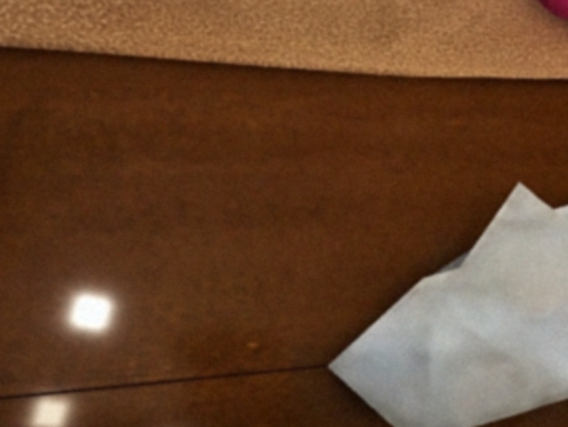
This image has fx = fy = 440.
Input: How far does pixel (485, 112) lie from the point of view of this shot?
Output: About 23.9 cm from the camera.
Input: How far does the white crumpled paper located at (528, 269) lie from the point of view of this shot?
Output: About 19.7 cm from the camera.
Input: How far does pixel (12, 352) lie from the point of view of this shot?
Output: About 17.8 cm from the camera.
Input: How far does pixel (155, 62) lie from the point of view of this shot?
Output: About 22.2 cm from the camera.
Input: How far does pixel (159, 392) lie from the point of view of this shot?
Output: About 17.9 cm from the camera.
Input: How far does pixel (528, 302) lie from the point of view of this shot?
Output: About 19.8 cm from the camera.
